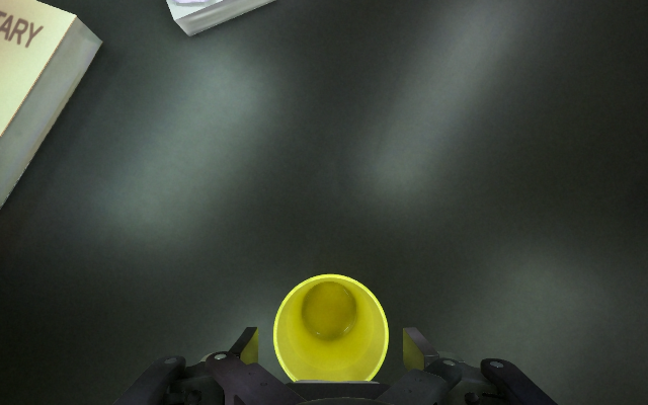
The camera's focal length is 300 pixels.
The surface at [397, 314] is less than 62 cm from camera, true? (Y/N)
Answer: Y
What's the camera's distance to the yellow cup located at [340, 343]?
Answer: roughly 26.1 cm
Estimate the distance from the camera to the surface at [418, 99].
Answer: roughly 31.6 cm
